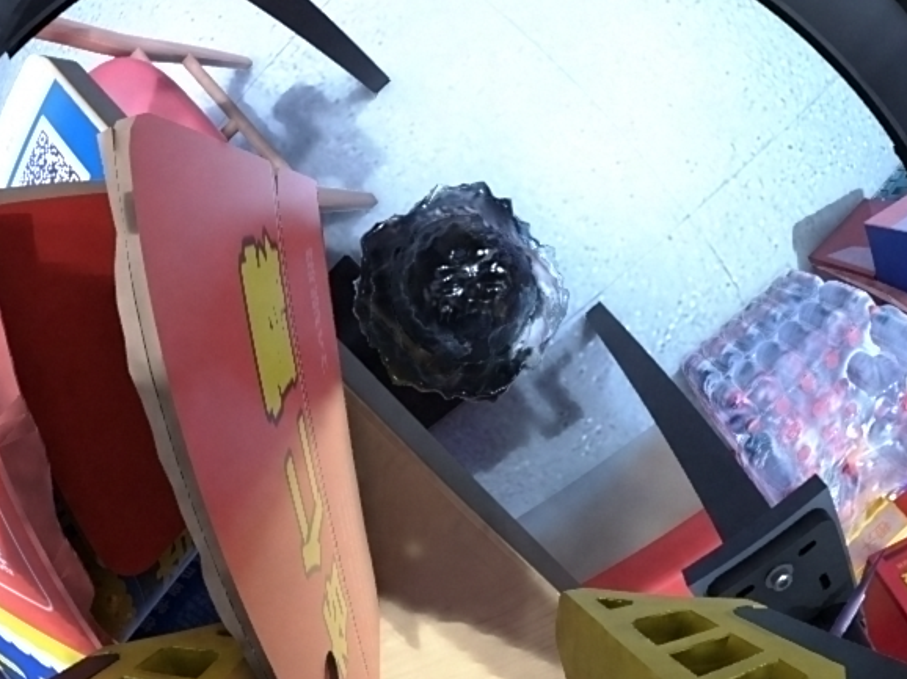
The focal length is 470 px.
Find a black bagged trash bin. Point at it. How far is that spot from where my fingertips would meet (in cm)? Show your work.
Where the fingertips would meet: at (425, 628), depth ≈ 8.4 cm
Black bagged trash bin: at (432, 309), depth ≈ 87.4 cm
Ahead = object depth − fingertip depth = 87.4 − 8.4 = 79.0 cm
Right of the fingertips ≈ 5.5 cm
Down from the fingertips ≈ -16.6 cm
Total distance = √(ahead² + right² + down²) = √(79.0² + 5.5² + (-16.6)²) = 80.9 cm
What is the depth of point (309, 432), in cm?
11.6
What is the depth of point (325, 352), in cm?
15.5
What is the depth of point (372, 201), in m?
0.848
